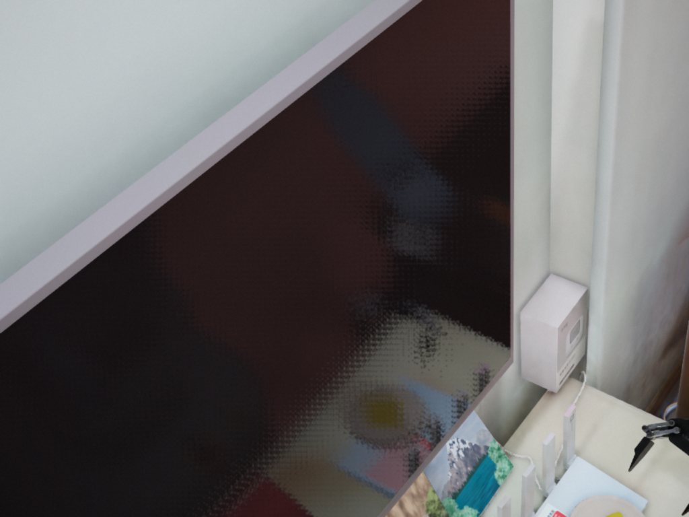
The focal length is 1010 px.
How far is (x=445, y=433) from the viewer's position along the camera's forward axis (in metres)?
1.404

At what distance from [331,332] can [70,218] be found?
31.6 centimetres

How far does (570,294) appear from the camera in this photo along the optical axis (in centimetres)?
175.3

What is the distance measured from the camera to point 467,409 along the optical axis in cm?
143.8

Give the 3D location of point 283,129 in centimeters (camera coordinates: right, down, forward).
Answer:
(-5.2, -11.0, 85.9)

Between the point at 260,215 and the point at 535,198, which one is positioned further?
the point at 535,198

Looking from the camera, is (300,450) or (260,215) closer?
(260,215)

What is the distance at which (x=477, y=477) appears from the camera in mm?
1662

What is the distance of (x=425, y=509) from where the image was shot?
5.081 ft

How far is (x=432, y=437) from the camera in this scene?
4.500 feet

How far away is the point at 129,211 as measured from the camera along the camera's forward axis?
75.7 cm

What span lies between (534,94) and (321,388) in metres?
0.641

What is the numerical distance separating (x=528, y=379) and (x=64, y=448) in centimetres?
119.5

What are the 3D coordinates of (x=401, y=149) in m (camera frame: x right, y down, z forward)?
(0.058, -0.110, 1.025)

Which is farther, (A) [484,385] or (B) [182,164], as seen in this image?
(A) [484,385]

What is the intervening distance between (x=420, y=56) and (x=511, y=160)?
0.297m

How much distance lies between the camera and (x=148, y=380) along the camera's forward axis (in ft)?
2.760
